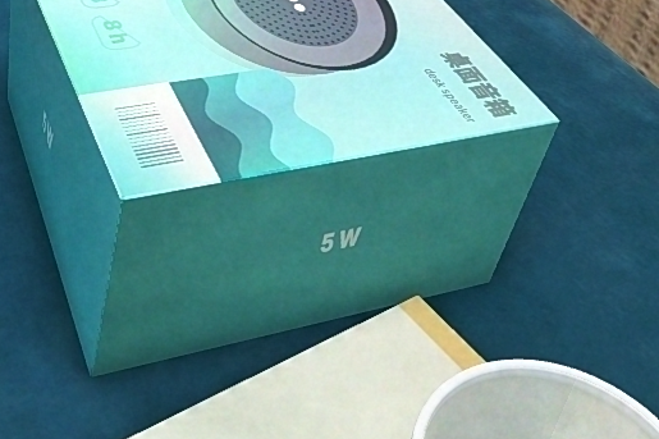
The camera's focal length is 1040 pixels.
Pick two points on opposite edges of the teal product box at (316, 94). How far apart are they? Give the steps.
Physical size: about 18.9 cm
Edges: (26, 164), (493, 53)
Apparent size = sqrt((493 - 26)^2 + (164 - 53)^2) = 480 px
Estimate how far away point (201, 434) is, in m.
0.34
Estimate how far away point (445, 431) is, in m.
0.28
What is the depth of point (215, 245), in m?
0.34
